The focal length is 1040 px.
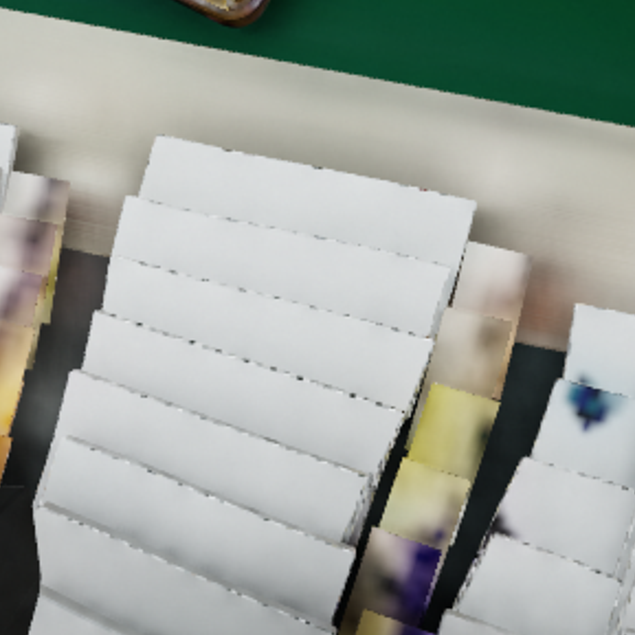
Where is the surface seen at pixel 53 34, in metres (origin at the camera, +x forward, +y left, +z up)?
(0.204, 0.053, 0.057)

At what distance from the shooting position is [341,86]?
7.83 inches

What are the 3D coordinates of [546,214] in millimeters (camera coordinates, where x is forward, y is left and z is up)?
(193, -43, 19)

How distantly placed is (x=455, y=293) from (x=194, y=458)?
0.053 metres

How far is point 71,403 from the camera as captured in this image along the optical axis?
18.4 cm

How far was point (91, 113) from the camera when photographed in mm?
202

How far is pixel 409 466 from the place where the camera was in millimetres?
183

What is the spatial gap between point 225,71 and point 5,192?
0.155 feet

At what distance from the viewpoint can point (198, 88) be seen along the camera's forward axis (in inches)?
7.91

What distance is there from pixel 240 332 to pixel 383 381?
0.026 metres

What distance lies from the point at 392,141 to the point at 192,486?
7.3 centimetres

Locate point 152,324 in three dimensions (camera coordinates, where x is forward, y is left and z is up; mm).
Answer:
(187, 29, -1)

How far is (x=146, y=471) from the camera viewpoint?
0.586 ft

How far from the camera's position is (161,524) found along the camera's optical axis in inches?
7.09

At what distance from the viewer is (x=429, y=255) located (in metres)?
0.184

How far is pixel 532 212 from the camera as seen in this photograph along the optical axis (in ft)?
0.636
